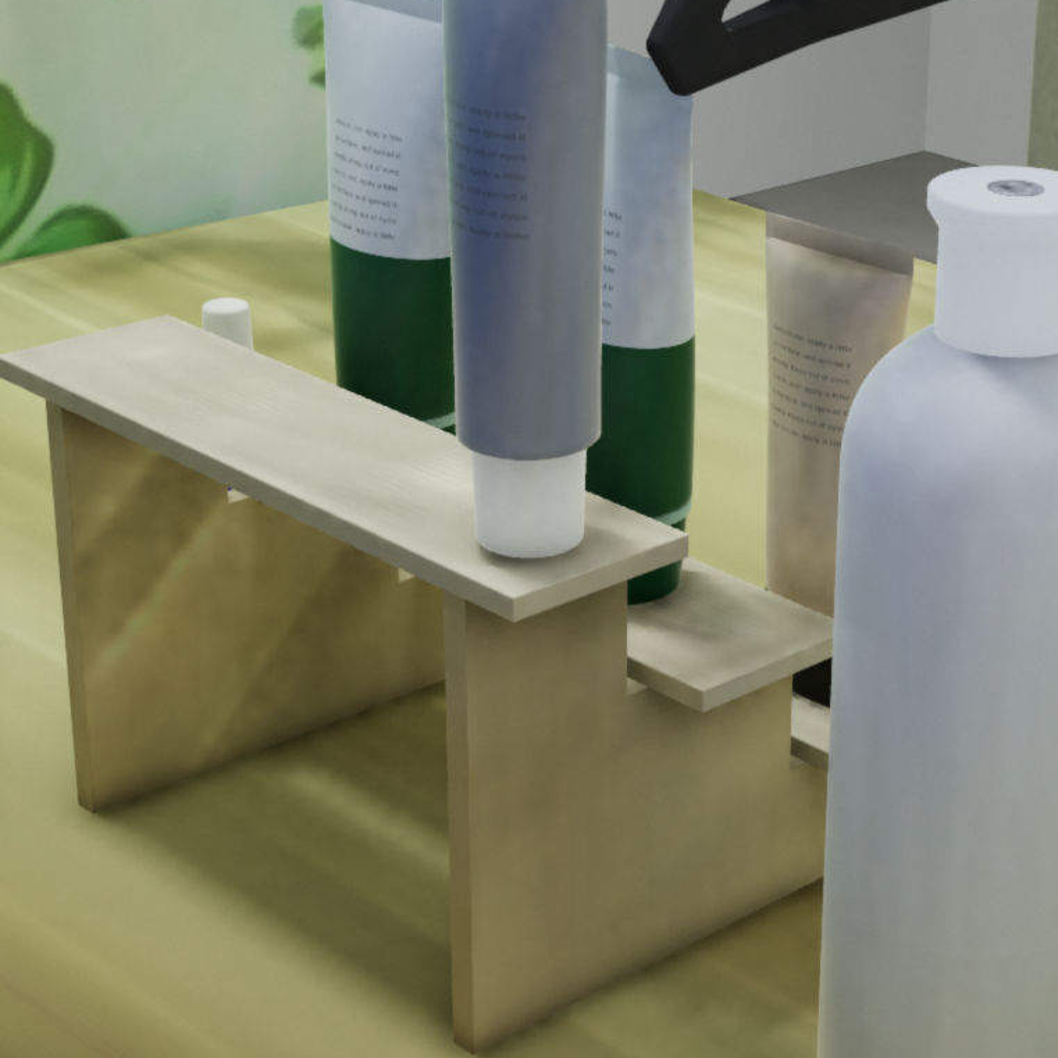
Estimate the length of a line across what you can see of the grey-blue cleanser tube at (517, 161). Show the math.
True size ≈ 3.1 cm
Edges: (446, 161), (604, 161)
Apparent size = 604 - 446 = 158 px
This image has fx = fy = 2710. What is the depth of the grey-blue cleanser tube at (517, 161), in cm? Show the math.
Depth = focal length × true size / apparent size = 2710 × 3.1 / 158 = 53.2 cm
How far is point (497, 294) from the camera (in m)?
0.537
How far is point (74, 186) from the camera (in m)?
1.164
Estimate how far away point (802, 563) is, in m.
0.665
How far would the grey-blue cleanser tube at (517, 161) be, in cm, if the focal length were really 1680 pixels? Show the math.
Depth = focal length × true size / apparent size = 1680 × 3.1 / 158 = 33.0 cm
